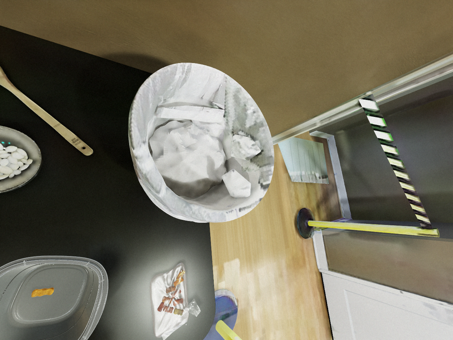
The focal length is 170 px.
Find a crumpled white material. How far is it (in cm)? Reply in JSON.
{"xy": [191, 152], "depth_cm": 36.4}
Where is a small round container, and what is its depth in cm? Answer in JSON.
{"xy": [6, 135], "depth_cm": 32.3}
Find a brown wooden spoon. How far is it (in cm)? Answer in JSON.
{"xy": [73, 138], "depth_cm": 39.5}
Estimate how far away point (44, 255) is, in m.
0.34
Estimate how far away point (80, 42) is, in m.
0.42
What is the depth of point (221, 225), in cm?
135.8
